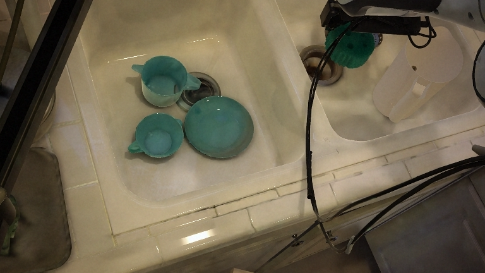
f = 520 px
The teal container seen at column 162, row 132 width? 9.7 centimetres
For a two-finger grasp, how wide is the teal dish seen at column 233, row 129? 15.1 centimetres
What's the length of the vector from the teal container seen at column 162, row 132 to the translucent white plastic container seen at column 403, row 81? 51.8 centimetres
